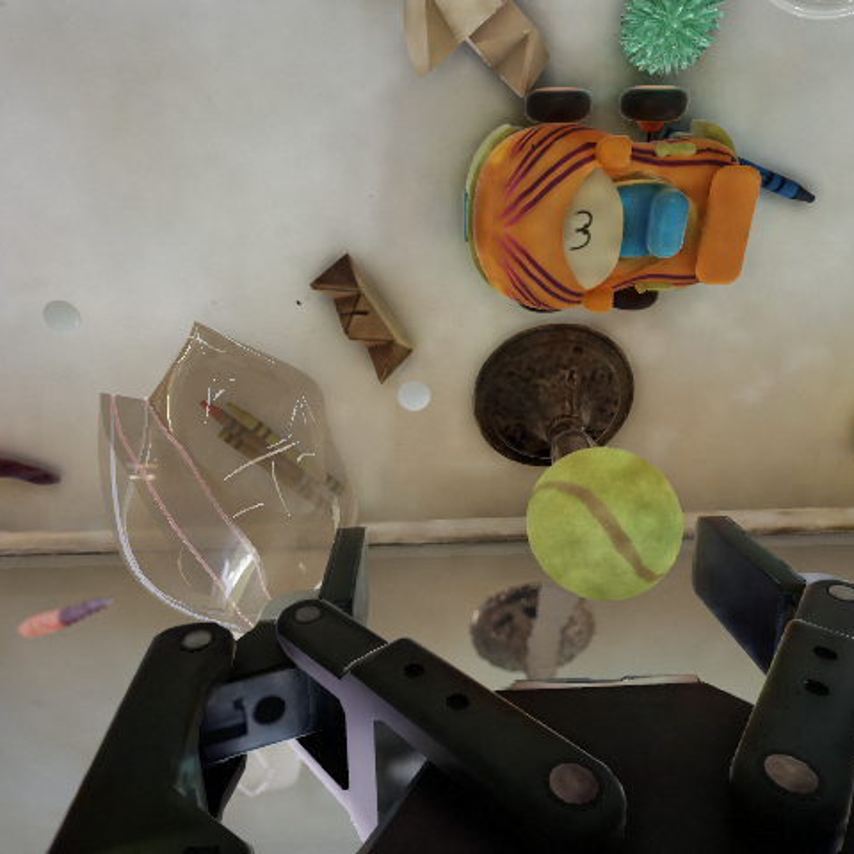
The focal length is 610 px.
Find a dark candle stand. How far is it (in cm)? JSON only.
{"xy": [518, 399], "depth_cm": 34.4}
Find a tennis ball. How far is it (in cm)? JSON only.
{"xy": [623, 532], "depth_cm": 22.9}
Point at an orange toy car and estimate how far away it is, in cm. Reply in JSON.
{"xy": [636, 237], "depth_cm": 27.0}
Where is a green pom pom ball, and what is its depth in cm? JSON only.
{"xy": [675, 36], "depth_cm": 24.2}
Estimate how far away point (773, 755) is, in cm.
7.2
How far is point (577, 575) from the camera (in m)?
0.239
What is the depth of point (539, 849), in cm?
6.7
